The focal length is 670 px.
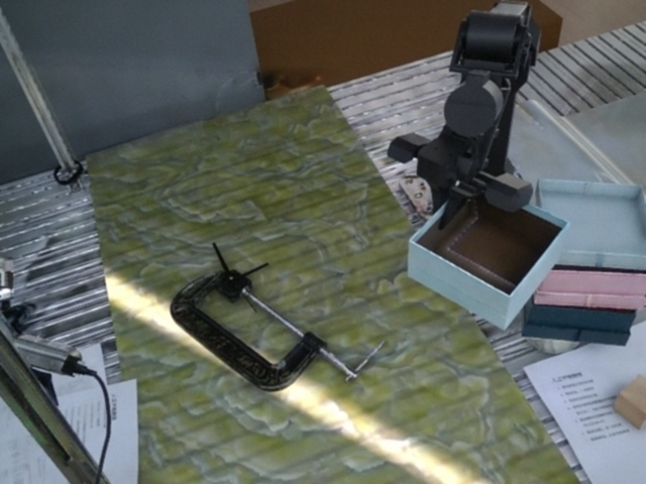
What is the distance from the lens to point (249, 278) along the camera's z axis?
50.30 inches

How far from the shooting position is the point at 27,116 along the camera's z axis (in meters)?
1.473

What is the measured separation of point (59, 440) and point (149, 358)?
40.5 cm

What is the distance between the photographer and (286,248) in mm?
1321

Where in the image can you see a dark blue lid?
(579, 337)

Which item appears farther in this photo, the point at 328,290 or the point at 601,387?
the point at 328,290

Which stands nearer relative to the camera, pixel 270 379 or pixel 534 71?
pixel 270 379

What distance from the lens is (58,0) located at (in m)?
1.334

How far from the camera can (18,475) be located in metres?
1.051

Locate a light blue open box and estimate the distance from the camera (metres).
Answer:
[502, 275], 0.880 metres

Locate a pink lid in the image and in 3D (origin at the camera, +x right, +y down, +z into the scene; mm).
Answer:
(552, 298), at (339, 84, 989)

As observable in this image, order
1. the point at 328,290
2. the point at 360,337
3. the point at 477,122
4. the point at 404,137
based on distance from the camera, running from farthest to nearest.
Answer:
the point at 328,290
the point at 360,337
the point at 404,137
the point at 477,122

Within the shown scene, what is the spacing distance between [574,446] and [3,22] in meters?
1.215

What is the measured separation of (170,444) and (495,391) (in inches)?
20.58

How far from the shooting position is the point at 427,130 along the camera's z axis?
1525mm

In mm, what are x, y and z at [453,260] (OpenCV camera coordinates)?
(176, 25, 904)

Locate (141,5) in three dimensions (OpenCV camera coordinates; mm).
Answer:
(-378, -494, 1402)

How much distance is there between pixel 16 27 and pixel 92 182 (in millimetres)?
353

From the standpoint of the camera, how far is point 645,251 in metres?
0.959

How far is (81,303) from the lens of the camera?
1279 mm
